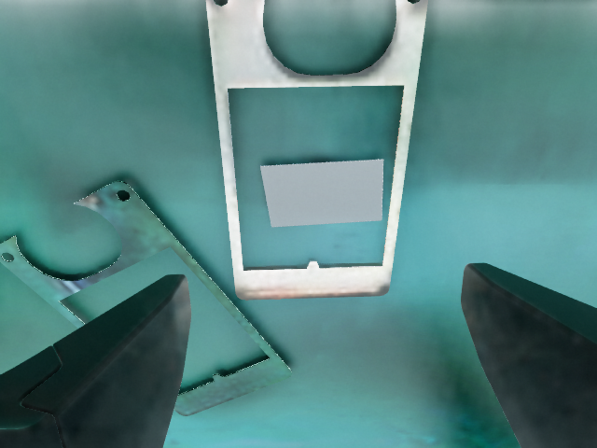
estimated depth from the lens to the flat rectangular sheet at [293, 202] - 6 inches.
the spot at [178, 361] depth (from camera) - 4 inches.
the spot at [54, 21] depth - 5 inches.
